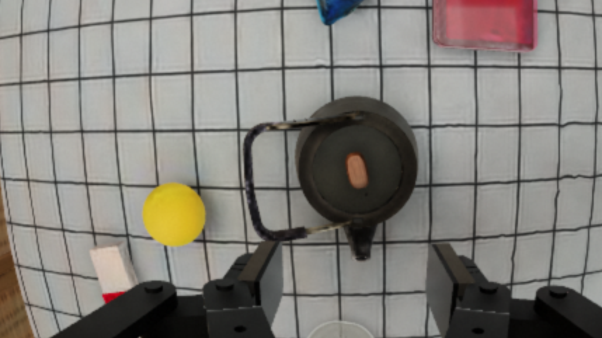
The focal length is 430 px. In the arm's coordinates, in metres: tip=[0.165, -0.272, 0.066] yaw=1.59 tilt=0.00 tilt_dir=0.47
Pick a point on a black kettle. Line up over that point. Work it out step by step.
Black kettle: pixel (359, 107)
Where the gripper would land: (352, 186)
Offset right in the image ≈ 0.004 m
Offset up in the image ≈ 0.052 m
Image right, in the arm's axes = (cos(yaw), sin(yaw)) = (cos(1.59), sin(1.59)) = (-0.019, 1.000)
Image up, in the arm's axes = (-sin(yaw), cos(yaw)) = (-1.000, -0.019)
Move = offset right × image right + offset up × image up = 0.004 × (-0.019, 1.000) + 0.052 × (-1.000, -0.019) = (-0.052, 0.003) m
New position = tip + move = (0.165, -0.272) + (-0.052, 0.003) = (0.113, -0.269) m
Distance to move = √((-0.052)² + 0.003²) = 0.052 m
Lined up before moving (within 0.02 m)? 0.052 ≥ 0.02, so no
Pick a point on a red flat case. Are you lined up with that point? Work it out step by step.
Red flat case: pixel (500, 3)
Where the gripper would land: (352, 186)
Offset right in the image ≈ 0.114 m
Offset up in the image ≈ 0.133 m
Image right, in the arm's axes = (cos(yaw), sin(yaw)) = (cos(1.59), sin(1.59)) = (-0.019, 1.000)
Image up, in the arm's axes = (-sin(yaw), cos(yaw)) = (-1.000, -0.019)
Move = offset right × image right + offset up × image up = 0.114 × (-0.019, 1.000) + 0.133 × (-1.000, -0.019) = (-0.135, 0.111) m
New position = tip + move = (0.165, -0.272) + (-0.135, 0.111) = (0.030, -0.161) m
Distance to move = √((-0.135)² + 0.111²) = 0.175 m
Lined up (within 0.02 m)? 0.175 ≥ 0.02, so no
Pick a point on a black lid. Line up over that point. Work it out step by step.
Black lid: pixel (350, 163)
Where the gripper would land: (352, 186)
Offset right in the image ≈ -0.003 m
Offset up in the image ≈ 0.016 m
Image right, in the arm's axes = (cos(yaw), sin(yaw)) = (cos(1.59), sin(1.59)) = (-0.019, 1.000)
Image up, in the arm's axes = (-sin(yaw), cos(yaw)) = (-1.000, -0.019)
Move = offset right × image right + offset up × image up = -0.003 × (-0.019, 1.000) + 0.016 × (-1.000, -0.019) = (-0.016, -0.003) m
New position = tip + move = (0.165, -0.272) + (-0.016, -0.003) = (0.149, -0.275) m
Distance to move = √((-0.016)² + (-0.003)²) = 0.016 m
Lined up before moving (within 0.02 m)? 0.016 < 0.02, so yes
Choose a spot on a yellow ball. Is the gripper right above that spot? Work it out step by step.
Yellow ball: pixel (184, 215)
Where the gripper would land: (352, 186)
Offset right in the image ≈ -0.125 m
Offset up in the image ≈ -0.030 m
Image right, in the arm's axes = (cos(yaw), sin(yaw)) = (cos(1.59), sin(1.59)) = (-0.019, 1.000)
Image up, in the arm's axes = (-sin(yaw), cos(yaw)) = (-1.000, -0.019)
Move = offset right × image right + offset up × image up = -0.125 × (-0.019, 1.000) + (-0.030) × (-1.000, -0.019) = (0.032, -0.124) m
New position = tip + move = (0.165, -0.272) + (0.032, -0.124) = (0.197, -0.396) m
Distance to move = √(0.032² + (-0.124)²) = 0.128 m
Lined up (within 0.02 m)? 0.128 ≥ 0.02, so no
